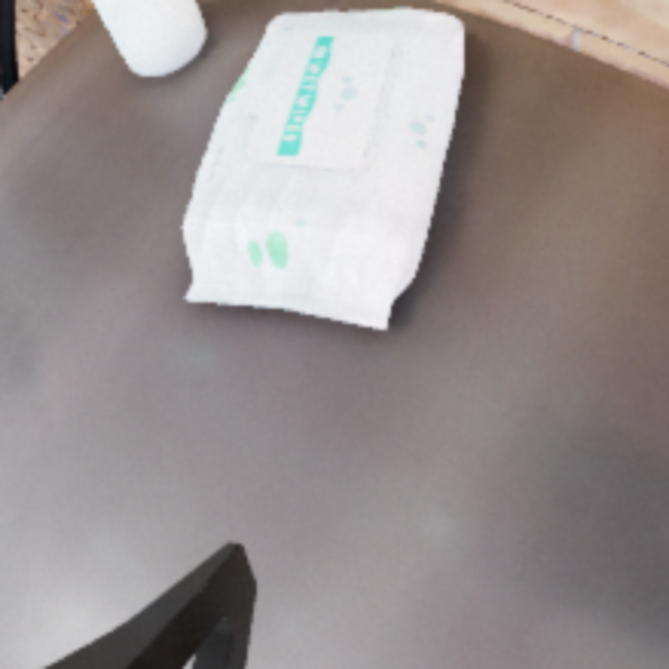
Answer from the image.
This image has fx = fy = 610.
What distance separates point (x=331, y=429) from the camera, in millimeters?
271 mm

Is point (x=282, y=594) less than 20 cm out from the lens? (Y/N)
N

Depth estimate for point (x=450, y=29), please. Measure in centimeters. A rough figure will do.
31 cm

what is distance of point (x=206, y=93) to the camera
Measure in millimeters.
375 mm

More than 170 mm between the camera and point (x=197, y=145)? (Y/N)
Y

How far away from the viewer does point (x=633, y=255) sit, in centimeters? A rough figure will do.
27 cm

